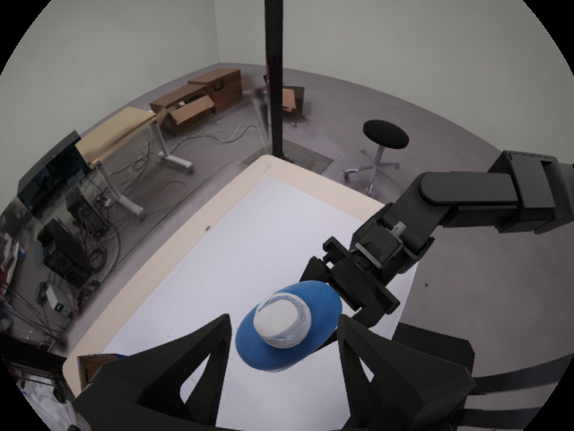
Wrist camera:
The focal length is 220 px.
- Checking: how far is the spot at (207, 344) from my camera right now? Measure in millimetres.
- 73 millimetres.
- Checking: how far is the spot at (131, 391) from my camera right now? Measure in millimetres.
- 31 millimetres.
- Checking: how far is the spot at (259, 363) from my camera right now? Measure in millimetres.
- 120 millimetres.
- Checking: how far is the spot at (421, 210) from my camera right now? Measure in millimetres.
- 222 millimetres.
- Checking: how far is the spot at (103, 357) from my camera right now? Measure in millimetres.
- 212 millimetres.
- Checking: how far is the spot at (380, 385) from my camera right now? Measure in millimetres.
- 603 millimetres.
